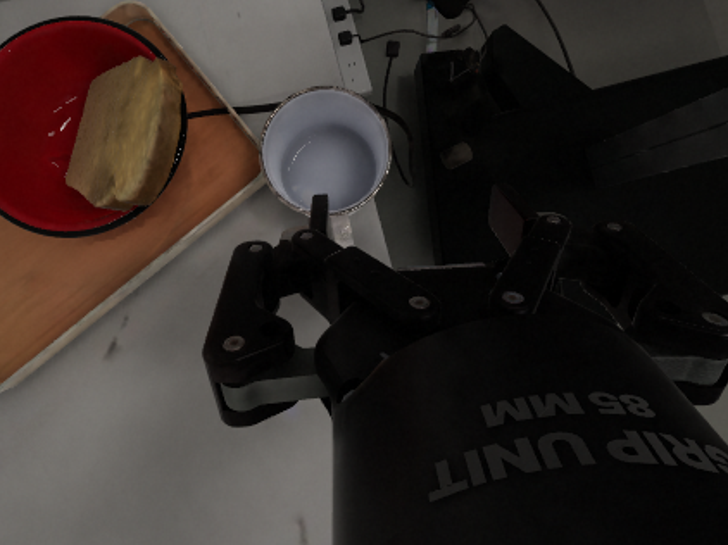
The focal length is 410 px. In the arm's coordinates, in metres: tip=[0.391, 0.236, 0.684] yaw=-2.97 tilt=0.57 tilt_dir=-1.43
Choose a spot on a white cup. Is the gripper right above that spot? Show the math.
White cup: at (309, 162)
Going straight down, the gripper lands at: (356, 240)
Gap right in the picture ≈ -0.057 m
Gap up in the picture ≈ 0.053 m
Picture right, in the arm's axes = (cos(yaw), sin(yaw)) = (cos(-2.97), sin(-2.97)) = (-0.985, -0.171)
Picture up, in the arm's axes = (-sin(yaw), cos(yaw)) = (0.171, -0.985)
Move = gap right × picture right + gap up × picture up = -0.057 × (-0.985, -0.171) + 0.053 × (0.171, -0.985) = (0.065, -0.042) m
Goal = tip + move = (0.391, 0.236) + (0.065, -0.042) = (0.456, 0.194) m
Length of the move = √(0.065² + (-0.042)²) = 0.077 m
Lined up (within 0.02 m)? 0.077 ≥ 0.02, so no
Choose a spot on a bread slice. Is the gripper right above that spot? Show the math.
Bread slice: at (109, 145)
Going straight down, the gripper lands at: (356, 240)
Gap right in the picture ≈ -0.187 m
Gap up in the picture ≈ 0.058 m
Picture right, in the arm's axes = (cos(yaw), sin(yaw)) = (cos(-2.97), sin(-2.97)) = (-0.985, -0.171)
Picture up, in the arm's axes = (-sin(yaw), cos(yaw)) = (0.171, -0.985)
Move = gap right × picture right + gap up × picture up = -0.187 × (-0.985, -0.171) + 0.058 × (0.171, -0.985) = (0.194, -0.025) m
Goal = tip + move = (0.391, 0.236) + (0.194, -0.025) = (0.585, 0.211) m
Length of the move = √(0.194² + (-0.025)²) = 0.196 m
Lined up (within 0.02 m)? 0.196 ≥ 0.02, so no
